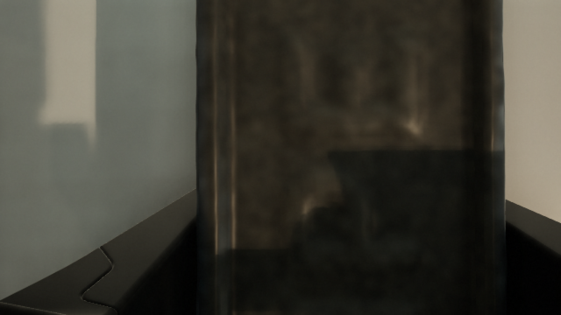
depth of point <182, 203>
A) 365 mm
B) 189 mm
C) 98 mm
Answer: C)
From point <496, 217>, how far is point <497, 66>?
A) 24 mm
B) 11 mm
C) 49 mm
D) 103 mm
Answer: A)
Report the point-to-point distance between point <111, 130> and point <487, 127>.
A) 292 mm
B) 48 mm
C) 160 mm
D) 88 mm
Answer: D)
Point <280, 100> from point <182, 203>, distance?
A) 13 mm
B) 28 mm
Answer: B)
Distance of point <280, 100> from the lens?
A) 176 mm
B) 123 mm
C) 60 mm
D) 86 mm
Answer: D)
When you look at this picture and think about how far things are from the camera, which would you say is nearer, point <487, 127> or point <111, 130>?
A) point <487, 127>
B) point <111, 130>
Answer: A)
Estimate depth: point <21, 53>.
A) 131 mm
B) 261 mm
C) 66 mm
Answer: A)
